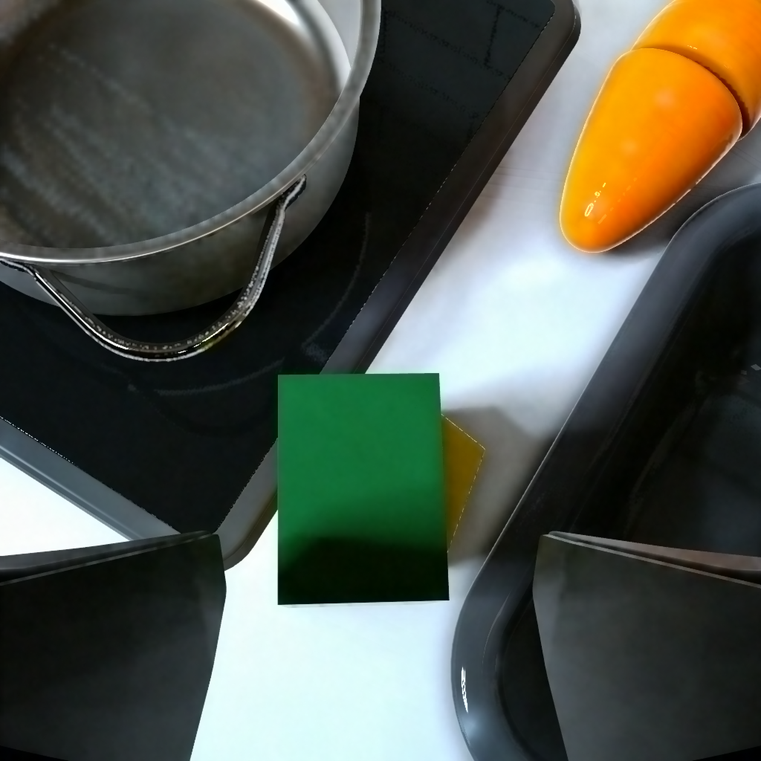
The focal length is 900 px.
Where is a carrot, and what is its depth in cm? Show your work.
Pixel: (644, 102)
Endpoints: (560, 223), (706, 69)
Size in pixels = sqrt((706 - 560)^2 + (223 - 69)^2) = 212 px
Real size ≈ 4.8 cm
Depth = focal length * real size / size in pixels = 900 * 4.8 / 212 = 20.4 cm
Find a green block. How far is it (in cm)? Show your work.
Pixel: (339, 449)
Endpoints: (360, 373), (363, 605)
Size in pixels = sqrt((363 - 360)^2 + (605 - 373)^2) = 232 px
Real size ≈ 3.6 cm
Depth = focal length * real size / size in pixels = 900 * 3.6 / 232 = 14.0 cm
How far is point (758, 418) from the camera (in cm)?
29.0
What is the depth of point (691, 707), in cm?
6.9
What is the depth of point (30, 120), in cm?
23.9
